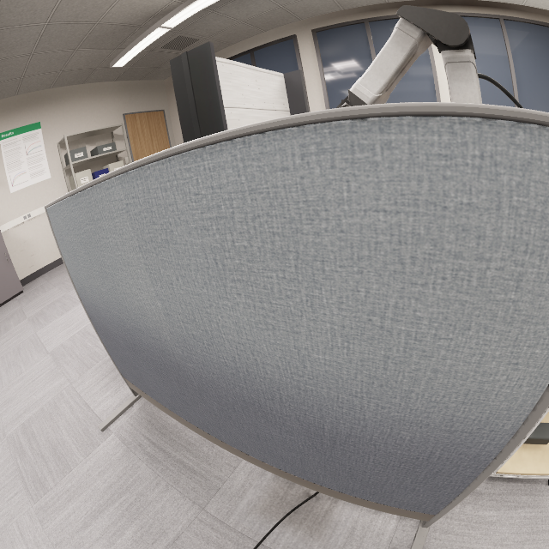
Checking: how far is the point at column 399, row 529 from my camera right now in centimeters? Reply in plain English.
Around 43.6 cm.

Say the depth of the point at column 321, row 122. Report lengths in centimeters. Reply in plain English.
Around 18.7 cm.

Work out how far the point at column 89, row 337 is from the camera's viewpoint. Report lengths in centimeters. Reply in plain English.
It's about 146.9 cm away.

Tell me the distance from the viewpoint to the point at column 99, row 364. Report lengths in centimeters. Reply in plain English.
The camera is 121.8 cm from the point at column 99, row 364.

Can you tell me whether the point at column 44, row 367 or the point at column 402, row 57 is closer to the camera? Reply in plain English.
The point at column 402, row 57 is closer.

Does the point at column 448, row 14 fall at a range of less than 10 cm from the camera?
no

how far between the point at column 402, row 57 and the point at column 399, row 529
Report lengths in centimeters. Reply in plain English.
Looks like 102.3 cm.

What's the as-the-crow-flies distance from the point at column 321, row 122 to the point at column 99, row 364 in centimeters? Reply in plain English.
I get 153.5 cm.

